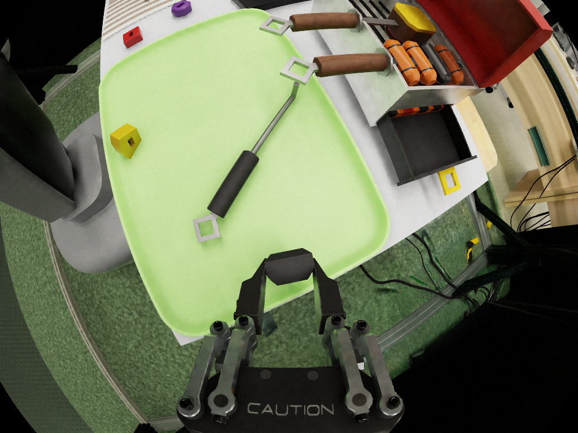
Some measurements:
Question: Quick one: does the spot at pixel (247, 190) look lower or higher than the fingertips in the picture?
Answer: higher

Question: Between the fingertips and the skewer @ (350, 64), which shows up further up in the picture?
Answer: the skewer @ (350, 64)

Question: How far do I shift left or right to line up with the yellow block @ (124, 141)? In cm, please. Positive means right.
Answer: -17

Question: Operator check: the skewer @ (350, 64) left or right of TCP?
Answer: right

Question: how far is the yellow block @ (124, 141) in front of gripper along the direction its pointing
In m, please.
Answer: 0.07

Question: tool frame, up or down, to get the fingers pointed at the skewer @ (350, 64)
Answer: up

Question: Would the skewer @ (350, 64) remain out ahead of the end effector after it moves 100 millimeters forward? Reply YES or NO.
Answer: NO

